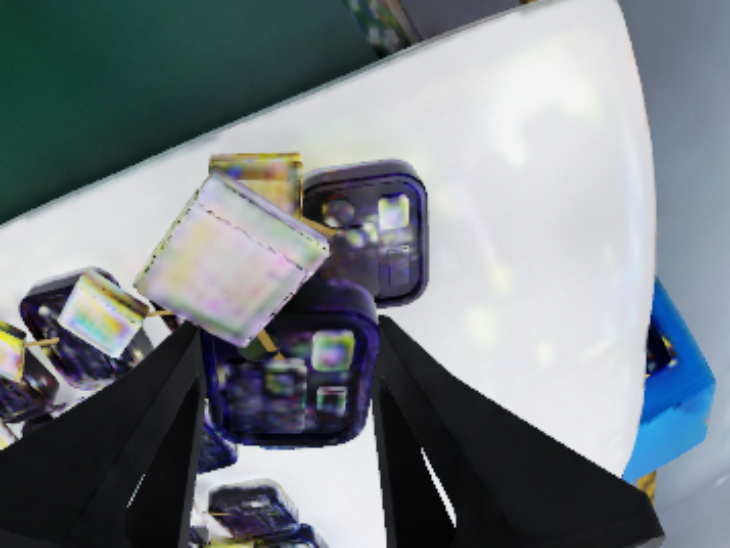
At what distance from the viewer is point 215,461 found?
0.693 ft

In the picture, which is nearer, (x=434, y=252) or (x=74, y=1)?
(x=74, y=1)

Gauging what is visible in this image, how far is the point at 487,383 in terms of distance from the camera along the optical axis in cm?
21.6

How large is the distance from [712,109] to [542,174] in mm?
1196

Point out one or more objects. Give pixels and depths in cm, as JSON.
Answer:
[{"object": "dark watch casing", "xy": [283, 393], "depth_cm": 11.6}]

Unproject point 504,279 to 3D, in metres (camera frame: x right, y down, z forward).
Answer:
(0.052, 0.003, 0.182)

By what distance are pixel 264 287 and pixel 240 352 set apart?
0.086ft

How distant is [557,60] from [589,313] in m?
0.111

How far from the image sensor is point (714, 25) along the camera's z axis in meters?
0.850

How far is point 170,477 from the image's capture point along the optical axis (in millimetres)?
90

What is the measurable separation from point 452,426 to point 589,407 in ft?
0.701

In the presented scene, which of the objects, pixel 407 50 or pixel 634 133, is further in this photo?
pixel 634 133

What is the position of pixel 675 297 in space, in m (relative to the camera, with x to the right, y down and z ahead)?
(0.948, 0.102, 1.310)

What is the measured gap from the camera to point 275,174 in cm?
12.3

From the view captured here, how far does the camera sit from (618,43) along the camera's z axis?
13.5 centimetres

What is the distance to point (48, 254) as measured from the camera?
150mm

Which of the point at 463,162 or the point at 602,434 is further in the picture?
the point at 602,434

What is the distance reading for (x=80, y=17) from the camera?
0.115 meters
